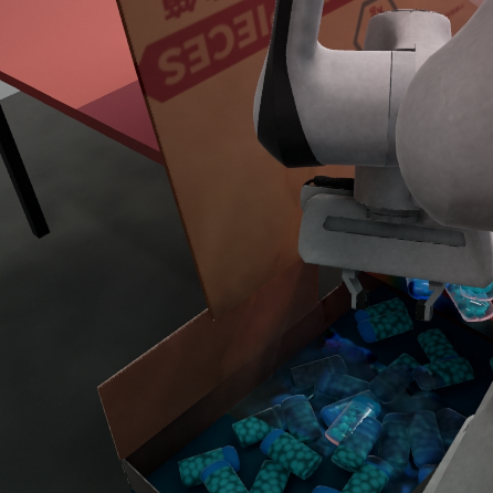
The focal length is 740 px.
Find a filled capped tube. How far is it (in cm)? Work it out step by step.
Position in the image: (337, 434)
Edge pixels: (326, 437), (366, 406)
Apparent size = √((366 − 326)² + (437 − 406)²) = 51 px
Actual size ≈ 5.9 cm
Distance from the camera = focal length × actual size / apparent size = 740 × 5.9 / 51 = 85.6 cm
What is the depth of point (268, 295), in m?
0.893
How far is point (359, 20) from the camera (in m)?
0.834
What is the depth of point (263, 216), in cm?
81.4
